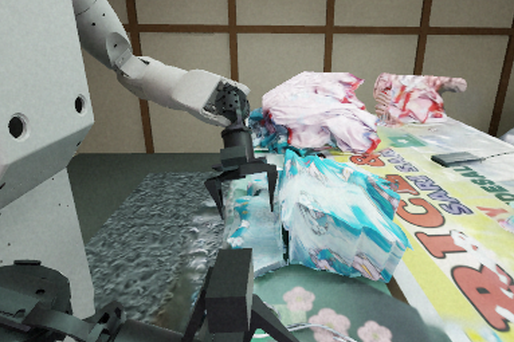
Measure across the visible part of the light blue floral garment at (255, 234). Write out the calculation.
Physical span ≈ 8.5 cm
Opposite edges: (228, 242), (273, 229)
Span in pixels = √((273 − 228)² + (242 − 229)²) = 47 px
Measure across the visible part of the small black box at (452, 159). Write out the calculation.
Physical span ≈ 14.6 cm
Opposite edges: (433, 162), (480, 156)
Span in pixels = √((480 − 433)² + (162 − 156)²) = 47 px
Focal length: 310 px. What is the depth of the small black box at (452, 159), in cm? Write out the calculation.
Distance from the camera = focal length × physical span ÷ span in pixels = 310 × 14.6 ÷ 47 = 96.3 cm
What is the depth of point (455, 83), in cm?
130.0
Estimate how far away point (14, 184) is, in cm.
37.9
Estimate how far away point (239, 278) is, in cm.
18.0
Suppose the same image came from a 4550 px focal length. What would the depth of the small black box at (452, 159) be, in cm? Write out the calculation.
Distance from the camera = focal length × physical span ÷ span in pixels = 4550 × 14.6 ÷ 47 = 1413.4 cm
